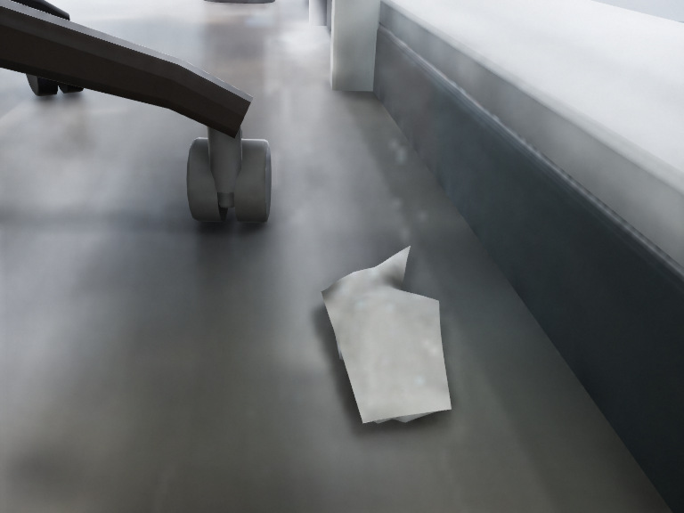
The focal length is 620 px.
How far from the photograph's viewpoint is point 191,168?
372 mm

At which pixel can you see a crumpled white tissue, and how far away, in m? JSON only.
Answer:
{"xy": [404, 386], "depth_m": 0.248}

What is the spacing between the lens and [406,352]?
0.861 feet

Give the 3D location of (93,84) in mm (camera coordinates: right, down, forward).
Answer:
(-136, -95, 337)

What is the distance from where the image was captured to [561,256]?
291 millimetres

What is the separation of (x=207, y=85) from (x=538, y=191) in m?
0.19

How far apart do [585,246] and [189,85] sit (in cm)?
22.2

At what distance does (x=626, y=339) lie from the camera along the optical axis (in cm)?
24.1

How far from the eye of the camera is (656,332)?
8.76 inches

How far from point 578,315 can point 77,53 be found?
0.29 meters

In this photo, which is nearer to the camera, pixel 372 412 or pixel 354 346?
pixel 372 412

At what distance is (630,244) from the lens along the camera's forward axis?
239mm

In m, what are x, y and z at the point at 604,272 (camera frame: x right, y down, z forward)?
(0.109, 0.006, 0.255)

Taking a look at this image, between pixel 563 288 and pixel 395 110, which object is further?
pixel 395 110

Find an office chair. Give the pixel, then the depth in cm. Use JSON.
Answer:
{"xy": [55, 38], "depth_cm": 32.5}

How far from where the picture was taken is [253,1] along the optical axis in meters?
1.43

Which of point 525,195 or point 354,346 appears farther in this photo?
point 525,195

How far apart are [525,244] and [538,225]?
0.02 m

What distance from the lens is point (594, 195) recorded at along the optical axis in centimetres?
27.9
